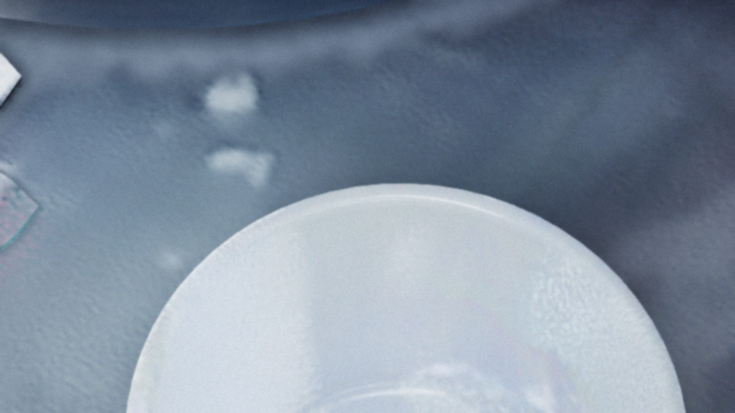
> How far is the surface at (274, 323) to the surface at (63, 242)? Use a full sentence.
In the real scene, the surface at (274, 323) and the surface at (63, 242) are separated by 0.061 m, point to point.
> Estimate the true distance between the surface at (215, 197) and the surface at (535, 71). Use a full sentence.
In the real scene, the surface at (215, 197) and the surface at (535, 71) are separated by 0.073 m, point to point.
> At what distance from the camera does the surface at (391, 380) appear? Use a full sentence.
The surface at (391, 380) appears at a camera distance of 0.591 m.
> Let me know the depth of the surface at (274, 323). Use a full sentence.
In camera coordinates, the surface at (274, 323) has a depth of 0.566 m.
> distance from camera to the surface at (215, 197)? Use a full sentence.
The camera sees the surface at (215, 197) at a depth of 0.611 m.
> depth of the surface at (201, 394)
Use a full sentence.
The surface at (201, 394) lies at roughly 0.556 m from the camera.
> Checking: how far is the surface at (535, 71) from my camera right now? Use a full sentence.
As far as I can tell, the surface at (535, 71) is 0.626 m from the camera.
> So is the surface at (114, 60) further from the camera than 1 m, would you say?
no
